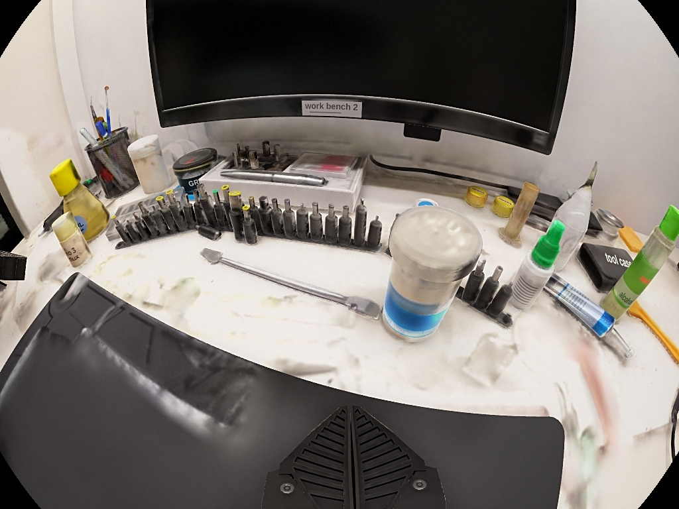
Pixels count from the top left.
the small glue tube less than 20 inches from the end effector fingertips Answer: Yes.
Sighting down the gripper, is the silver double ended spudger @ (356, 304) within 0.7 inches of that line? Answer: No.
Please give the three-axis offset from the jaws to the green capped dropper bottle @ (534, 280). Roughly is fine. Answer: Right 6 inches / up 2 inches / forward 3 inches.
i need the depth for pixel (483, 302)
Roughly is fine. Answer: 7 inches.
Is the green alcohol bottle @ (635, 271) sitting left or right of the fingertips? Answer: Right.
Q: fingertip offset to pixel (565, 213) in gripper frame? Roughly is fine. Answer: Right 8 inches / up 4 inches / forward 4 inches.
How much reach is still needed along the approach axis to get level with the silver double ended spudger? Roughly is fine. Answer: 4 inches.
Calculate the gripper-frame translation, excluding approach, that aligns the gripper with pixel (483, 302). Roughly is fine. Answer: Right 4 inches / up 1 inch.
